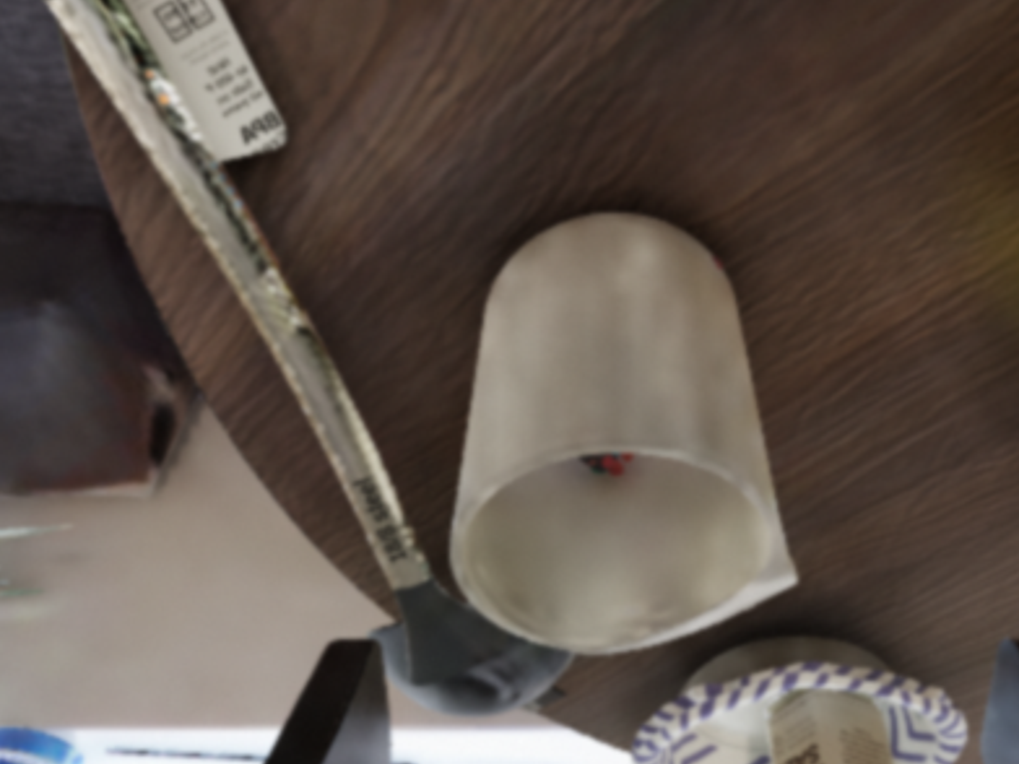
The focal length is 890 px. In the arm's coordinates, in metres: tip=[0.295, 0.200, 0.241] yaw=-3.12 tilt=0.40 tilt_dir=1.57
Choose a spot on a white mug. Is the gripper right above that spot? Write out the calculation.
White mug: pixel (560, 372)
Where the gripper would land: (642, 168)
Error right in the picture: about -0.020 m
Error up in the picture: about -0.012 m
Picture right, in the arm's axes = (cos(yaw), sin(yaw)) = (cos(-3.12), sin(-3.12)) = (-1.000, -0.022)
Picture up, in the arm's axes = (-sin(yaw), cos(yaw)) = (0.022, -1.000)
Move = error right * picture right + error up * picture up = -0.020 * (-1.000, -0.022) + (-0.012) * (0.022, -1.000) = (0.020, 0.012) m
Target = tip + move = (0.295, 0.200) + (0.020, 0.012) = (0.315, 0.212) m
Length of the move = sqrt(0.020^2 + 0.012^2) = 0.023 m
Lined up (within 0.02 m)? 0.023 >= 0.02, so no
